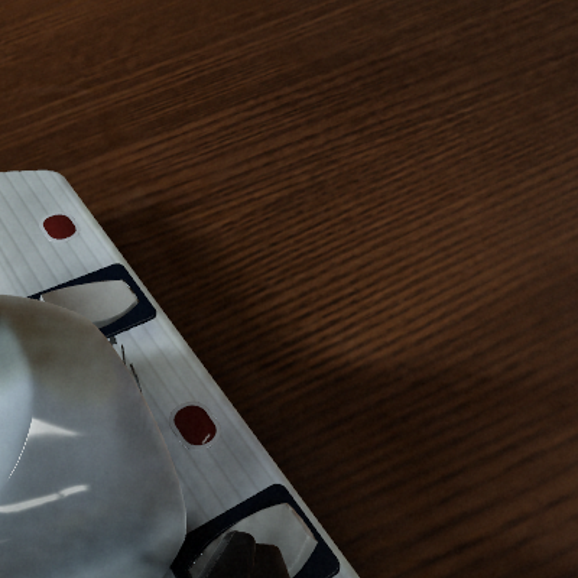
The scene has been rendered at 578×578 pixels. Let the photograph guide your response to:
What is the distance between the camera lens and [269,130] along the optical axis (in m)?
0.186

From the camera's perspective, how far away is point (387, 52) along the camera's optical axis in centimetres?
19.7

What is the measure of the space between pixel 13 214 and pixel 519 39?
13.3 centimetres

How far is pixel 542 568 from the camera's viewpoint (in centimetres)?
12.1

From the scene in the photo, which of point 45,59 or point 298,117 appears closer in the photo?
point 298,117

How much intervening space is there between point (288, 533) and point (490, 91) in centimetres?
12.5

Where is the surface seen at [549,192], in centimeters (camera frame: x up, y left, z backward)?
(2.1, -5.6, -16.3)

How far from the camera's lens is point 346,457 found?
13.5 cm

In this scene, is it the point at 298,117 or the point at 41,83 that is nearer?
the point at 298,117

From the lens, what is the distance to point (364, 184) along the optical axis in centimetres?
17.2

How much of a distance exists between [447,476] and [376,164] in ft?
0.250

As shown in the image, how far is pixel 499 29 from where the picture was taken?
0.643 ft

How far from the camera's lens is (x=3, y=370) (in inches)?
3.21

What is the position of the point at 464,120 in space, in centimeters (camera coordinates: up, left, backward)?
(4.0, -4.2, -17.9)

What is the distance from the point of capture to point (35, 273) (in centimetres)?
13.7

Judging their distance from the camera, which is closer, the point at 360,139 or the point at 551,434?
the point at 551,434

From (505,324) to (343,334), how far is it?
31 mm

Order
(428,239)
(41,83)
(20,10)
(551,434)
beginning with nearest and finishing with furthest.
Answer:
(551,434) → (428,239) → (41,83) → (20,10)

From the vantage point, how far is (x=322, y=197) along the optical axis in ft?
0.561

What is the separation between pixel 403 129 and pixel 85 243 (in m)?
0.082

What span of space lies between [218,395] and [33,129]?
0.374 feet

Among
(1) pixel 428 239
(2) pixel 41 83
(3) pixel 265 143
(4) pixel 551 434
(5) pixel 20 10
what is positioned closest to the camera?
(4) pixel 551 434

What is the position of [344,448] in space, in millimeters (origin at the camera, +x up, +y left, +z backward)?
(-29, -10, -136)
